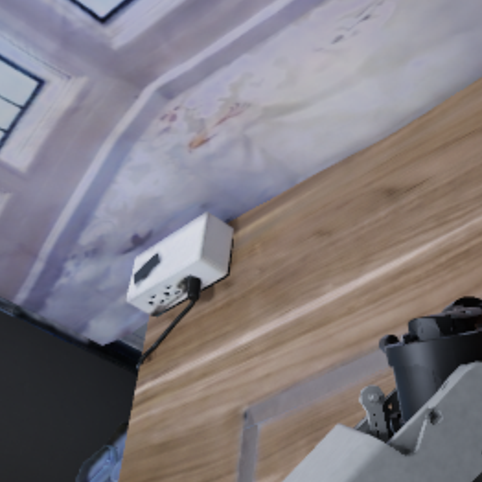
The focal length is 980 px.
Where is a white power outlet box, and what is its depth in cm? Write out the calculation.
Position in the image: (155, 295)
Edges: (127, 298), (233, 234)
Size in the image = √((233 - 127)² + (298 - 234)²) = 124 px
Physical size ≈ 15.4 cm
Distance = focal length · physical size / size in the image = 980 · 15.4 / 124 = 121.7 cm
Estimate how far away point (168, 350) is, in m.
1.16
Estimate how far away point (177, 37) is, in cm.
94.6
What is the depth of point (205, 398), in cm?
105.3
